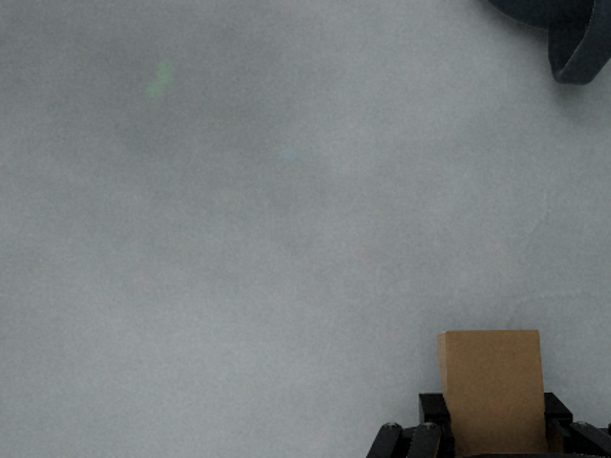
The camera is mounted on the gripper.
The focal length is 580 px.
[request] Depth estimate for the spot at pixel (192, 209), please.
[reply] 25.0 centimetres from the camera.
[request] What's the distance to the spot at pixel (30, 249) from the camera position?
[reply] Somewhere near 25.5 centimetres.
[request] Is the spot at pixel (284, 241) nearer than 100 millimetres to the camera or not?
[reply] no
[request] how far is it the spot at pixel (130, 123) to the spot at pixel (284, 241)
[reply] That's roughly 8.9 centimetres.
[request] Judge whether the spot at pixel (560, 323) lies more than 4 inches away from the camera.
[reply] yes
